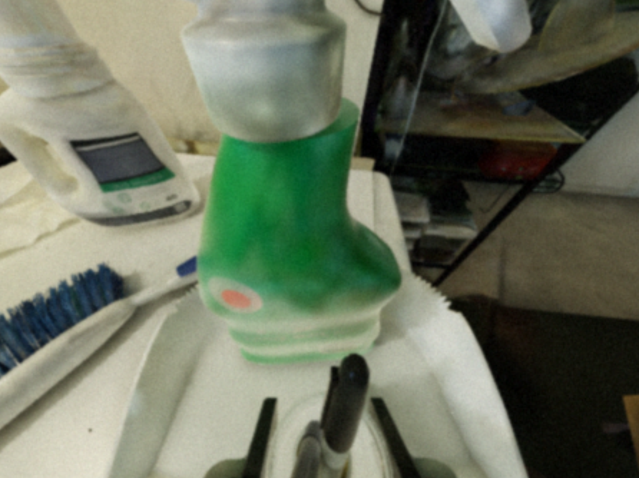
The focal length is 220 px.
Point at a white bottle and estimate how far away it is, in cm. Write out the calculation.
Pixel: (142, 186)
Endpoints: (48, 195), (146, 108)
Span in the image = √((146 − 48)² + (195 − 108)²) = 131 px
Real span ≈ 14.7 cm
Distance = focal length × real span ÷ span in the image = 220 × 14.7 ÷ 131 = 24.7 cm
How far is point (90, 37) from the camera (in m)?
0.41
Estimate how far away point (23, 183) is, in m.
0.33
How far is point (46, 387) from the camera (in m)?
0.17
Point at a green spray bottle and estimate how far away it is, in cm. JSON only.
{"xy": [280, 239], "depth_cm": 6.9}
